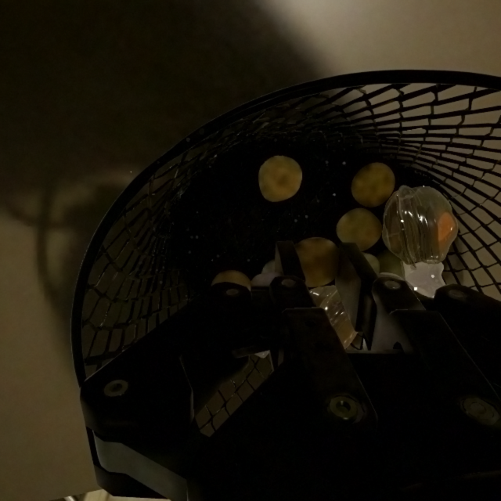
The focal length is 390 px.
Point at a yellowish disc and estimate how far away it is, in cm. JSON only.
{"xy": [376, 189], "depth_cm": 21.1}
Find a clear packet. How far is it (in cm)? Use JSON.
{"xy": [409, 230], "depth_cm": 20.3}
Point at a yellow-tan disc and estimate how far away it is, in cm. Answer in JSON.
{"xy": [285, 185], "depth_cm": 20.8}
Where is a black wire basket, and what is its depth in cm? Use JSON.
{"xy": [185, 196], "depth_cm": 21.5}
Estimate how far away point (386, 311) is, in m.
0.11
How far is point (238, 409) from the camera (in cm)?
8.2
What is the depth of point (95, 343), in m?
0.26
